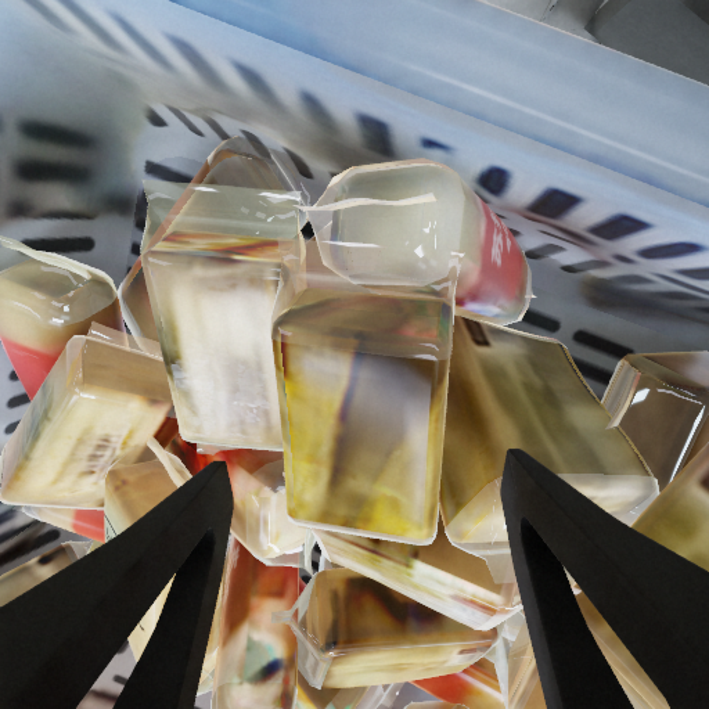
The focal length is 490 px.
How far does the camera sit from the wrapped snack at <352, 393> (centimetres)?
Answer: 11.9 centimetres.
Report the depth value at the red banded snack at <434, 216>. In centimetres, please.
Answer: 10.4 centimetres.
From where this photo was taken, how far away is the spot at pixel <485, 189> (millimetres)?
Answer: 123 millimetres.
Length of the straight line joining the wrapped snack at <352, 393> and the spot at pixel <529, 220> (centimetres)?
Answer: 7.0 centimetres.
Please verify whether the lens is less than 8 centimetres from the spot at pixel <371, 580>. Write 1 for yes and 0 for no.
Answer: 0
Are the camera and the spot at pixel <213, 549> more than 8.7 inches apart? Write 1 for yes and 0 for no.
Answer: 0
